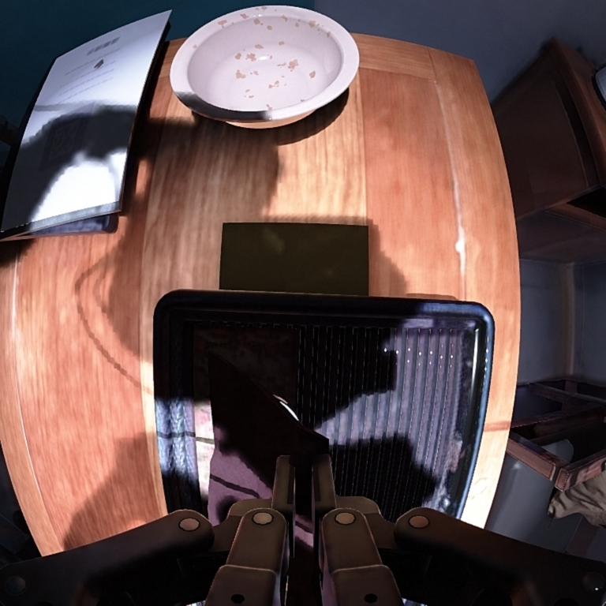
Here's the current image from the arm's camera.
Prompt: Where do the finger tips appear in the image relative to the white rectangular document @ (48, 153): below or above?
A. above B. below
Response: B

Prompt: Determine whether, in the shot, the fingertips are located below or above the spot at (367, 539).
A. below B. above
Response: B

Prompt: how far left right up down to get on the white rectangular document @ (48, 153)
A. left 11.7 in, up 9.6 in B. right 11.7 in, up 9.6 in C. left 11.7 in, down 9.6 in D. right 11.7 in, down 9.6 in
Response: A

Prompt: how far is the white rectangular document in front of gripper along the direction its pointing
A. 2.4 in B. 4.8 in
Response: B

